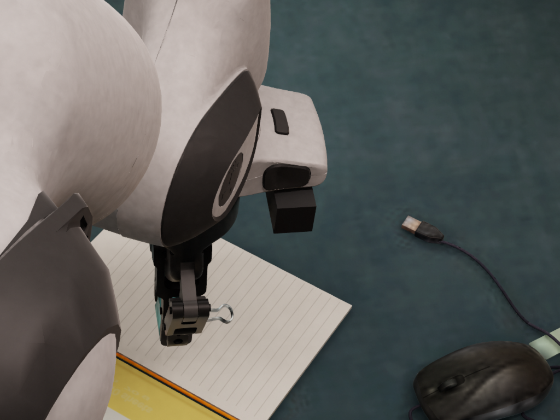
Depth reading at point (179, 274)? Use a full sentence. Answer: Point (179, 274) is at a depth of 110.4 centimetres.
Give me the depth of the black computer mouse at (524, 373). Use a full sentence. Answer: Seen from the camera, the black computer mouse at (524, 373) lies at a depth of 127.9 centimetres.
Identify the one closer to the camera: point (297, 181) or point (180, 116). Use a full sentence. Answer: Looking at point (297, 181) and point (180, 116), the camera sits closer to point (180, 116).
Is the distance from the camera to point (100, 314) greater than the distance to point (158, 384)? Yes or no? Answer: no
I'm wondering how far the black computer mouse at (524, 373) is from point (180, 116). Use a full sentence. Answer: Between point (180, 116) and the black computer mouse at (524, 373), the distance is 47.3 centimetres.
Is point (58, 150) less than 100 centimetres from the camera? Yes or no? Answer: yes
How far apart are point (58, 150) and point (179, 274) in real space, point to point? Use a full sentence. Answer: Between point (58, 150) and point (179, 274), the distance is 50.2 centimetres.
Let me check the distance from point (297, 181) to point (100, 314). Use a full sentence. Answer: Taking depth into account, point (297, 181) and point (100, 314) are 52.4 centimetres apart.
